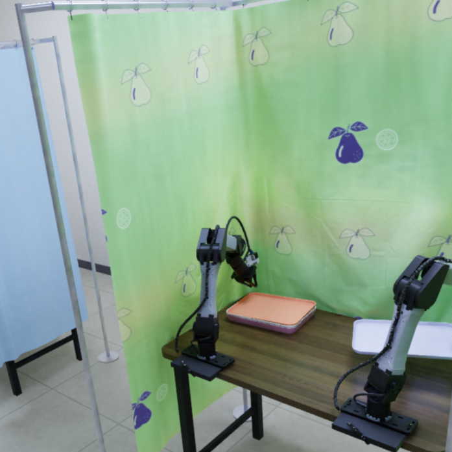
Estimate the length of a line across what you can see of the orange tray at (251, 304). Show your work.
Actual span ≈ 30.8 cm
Opposite edges: (235, 303), (307, 314)
Span in pixels = √((307 − 235)² + (314 − 303)²) = 73 px
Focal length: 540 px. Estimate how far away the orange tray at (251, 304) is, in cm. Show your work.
Distance = focal length × actual span / span in pixels = 540 × 30.8 / 73 = 227.8 cm
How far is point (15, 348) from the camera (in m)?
3.05
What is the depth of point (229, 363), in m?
1.87
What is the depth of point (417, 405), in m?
1.57
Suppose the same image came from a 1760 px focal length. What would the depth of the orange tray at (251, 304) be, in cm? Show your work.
Distance = focal length × actual span / span in pixels = 1760 × 30.8 / 73 = 742.6 cm
